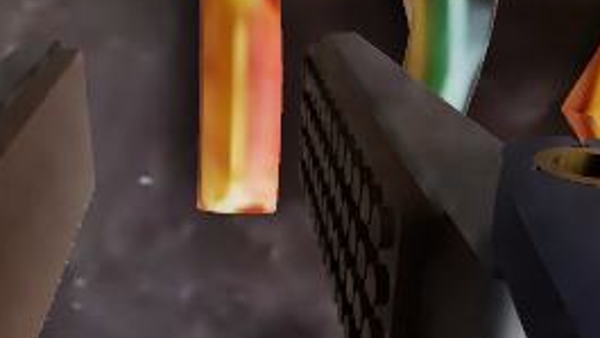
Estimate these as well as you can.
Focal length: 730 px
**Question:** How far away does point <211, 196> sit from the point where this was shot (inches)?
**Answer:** approx. 6.9 inches

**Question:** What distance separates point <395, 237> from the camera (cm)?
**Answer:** approx. 5.2 centimetres

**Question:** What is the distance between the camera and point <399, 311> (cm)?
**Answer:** approx. 5.3 centimetres

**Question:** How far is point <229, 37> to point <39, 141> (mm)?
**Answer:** approx. 106 millimetres

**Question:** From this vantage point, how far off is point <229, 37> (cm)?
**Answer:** approx. 17.3 centimetres

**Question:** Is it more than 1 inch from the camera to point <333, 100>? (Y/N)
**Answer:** Y

